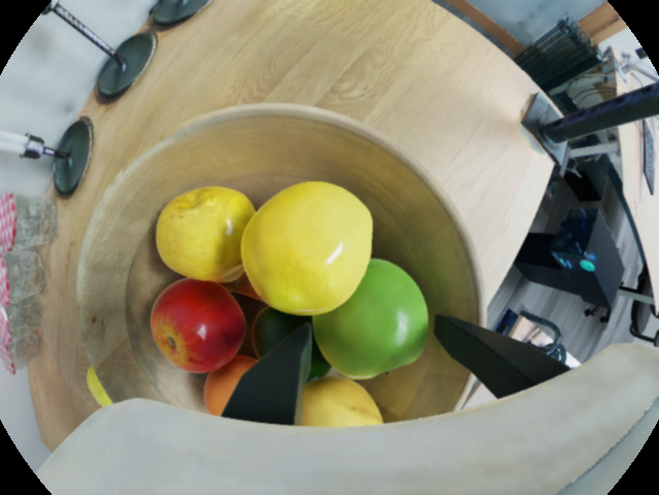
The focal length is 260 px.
Of the dark slatted rack seen at (549, 64) and the black candle holder seen at (128, 53), the lower depth value goes to the black candle holder.
The front-to-back separation from the yellow lemon seen at (327, 250) back to the red apple seen at (180, 321) is 0.040 metres.
The distance of the yellow fruit seen at (209, 241) from the red apple seen at (180, 321) is about 0.063 metres.
